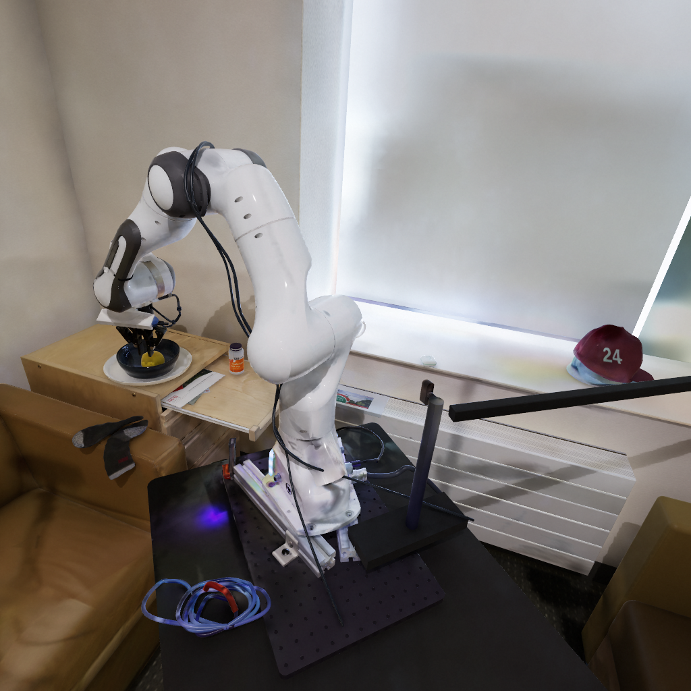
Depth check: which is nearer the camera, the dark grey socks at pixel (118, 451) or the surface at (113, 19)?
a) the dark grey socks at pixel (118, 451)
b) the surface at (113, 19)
a
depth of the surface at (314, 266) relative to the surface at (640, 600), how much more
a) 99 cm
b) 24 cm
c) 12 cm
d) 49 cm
d
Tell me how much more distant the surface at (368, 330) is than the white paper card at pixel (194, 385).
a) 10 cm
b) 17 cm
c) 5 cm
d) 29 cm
d
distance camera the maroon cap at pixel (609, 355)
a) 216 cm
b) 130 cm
b
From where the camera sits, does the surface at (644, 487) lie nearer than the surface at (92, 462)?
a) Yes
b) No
b
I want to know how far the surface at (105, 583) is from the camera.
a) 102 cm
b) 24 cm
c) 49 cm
a
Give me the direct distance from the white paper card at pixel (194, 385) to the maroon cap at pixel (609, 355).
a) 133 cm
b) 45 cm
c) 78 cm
a
